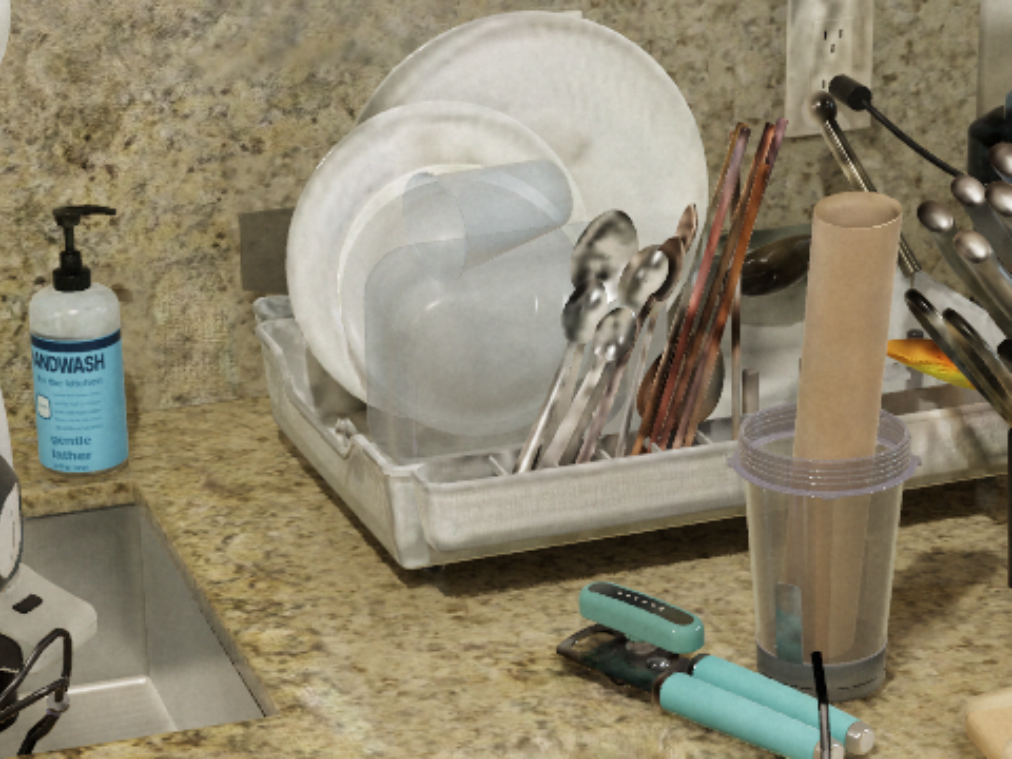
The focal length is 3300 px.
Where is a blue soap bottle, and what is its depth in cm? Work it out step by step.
Pixel: (74, 338)
Edge pixels: (73, 293), (84, 476)
Size in the image = sqrt((84 - 73)^2 + (476 - 293)^2) = 183 px
Real size: about 13.0 cm
Distance from the camera = focal length * real size / size in the image = 3300 * 13.0 / 183 = 234.4 cm
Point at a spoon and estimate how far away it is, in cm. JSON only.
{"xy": [582, 302], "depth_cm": 203.0}
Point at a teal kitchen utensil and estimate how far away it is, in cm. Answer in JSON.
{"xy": [785, 713], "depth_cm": 187.0}
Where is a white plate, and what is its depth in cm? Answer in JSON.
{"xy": [365, 216], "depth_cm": 221.8}
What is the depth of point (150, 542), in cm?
225.7
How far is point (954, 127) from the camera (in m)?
2.509
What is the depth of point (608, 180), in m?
2.302
